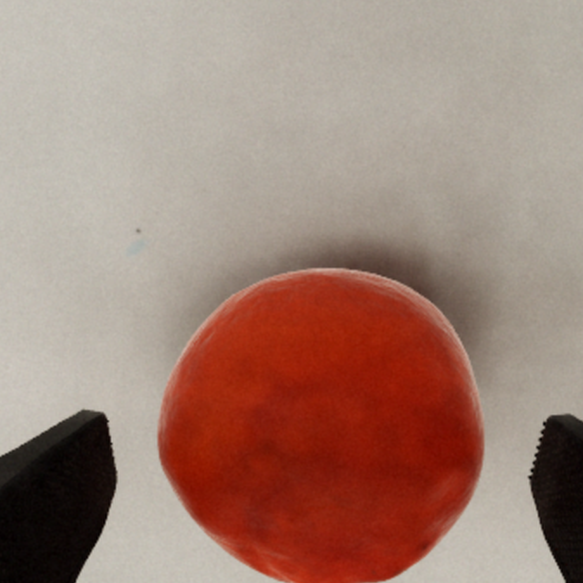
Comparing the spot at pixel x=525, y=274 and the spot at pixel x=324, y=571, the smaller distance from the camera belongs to the spot at pixel x=324, y=571.
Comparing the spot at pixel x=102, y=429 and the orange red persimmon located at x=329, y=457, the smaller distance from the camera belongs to the orange red persimmon located at x=329, y=457.
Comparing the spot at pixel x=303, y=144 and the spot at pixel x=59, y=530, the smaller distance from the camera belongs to the spot at pixel x=59, y=530.
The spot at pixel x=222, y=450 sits 9.7 centimetres from the camera.
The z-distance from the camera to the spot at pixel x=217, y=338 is 10.4 centimetres.
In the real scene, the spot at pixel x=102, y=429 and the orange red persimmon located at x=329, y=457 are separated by 5.4 centimetres, point to point.
